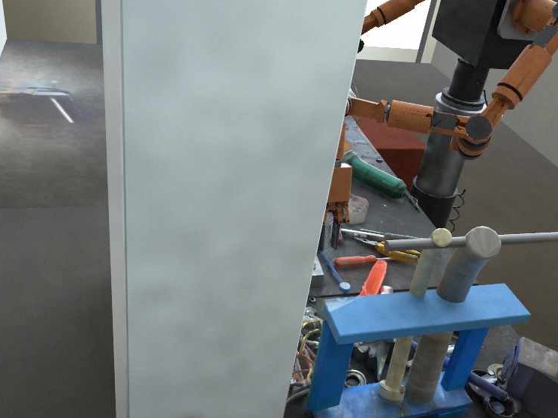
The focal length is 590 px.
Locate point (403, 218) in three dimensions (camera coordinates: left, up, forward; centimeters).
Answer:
(-34.7, -2.7, 162.0)

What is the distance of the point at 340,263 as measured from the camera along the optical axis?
137.6 cm

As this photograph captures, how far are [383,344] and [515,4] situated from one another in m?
0.96

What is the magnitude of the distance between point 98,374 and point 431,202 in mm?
1466

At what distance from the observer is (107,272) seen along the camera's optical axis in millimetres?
2900

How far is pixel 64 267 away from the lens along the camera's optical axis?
9.483 feet

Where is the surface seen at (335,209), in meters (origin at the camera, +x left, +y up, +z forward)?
(-0.131, -0.002, 1.357)

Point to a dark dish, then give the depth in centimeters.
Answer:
[498,408], 107.5 centimeters

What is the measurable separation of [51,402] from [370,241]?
1471mm

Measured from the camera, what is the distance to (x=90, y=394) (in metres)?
2.29

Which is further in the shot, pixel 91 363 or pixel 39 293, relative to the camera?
pixel 39 293

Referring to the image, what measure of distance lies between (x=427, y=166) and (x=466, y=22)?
1.549ft

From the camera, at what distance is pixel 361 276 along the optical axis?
137.9 cm

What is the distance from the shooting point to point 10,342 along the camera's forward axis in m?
2.46

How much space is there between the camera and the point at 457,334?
49.42 inches

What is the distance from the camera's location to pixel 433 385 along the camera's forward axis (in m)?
1.02

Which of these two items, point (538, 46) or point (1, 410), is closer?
point (538, 46)

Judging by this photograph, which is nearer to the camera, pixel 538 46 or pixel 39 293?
pixel 538 46
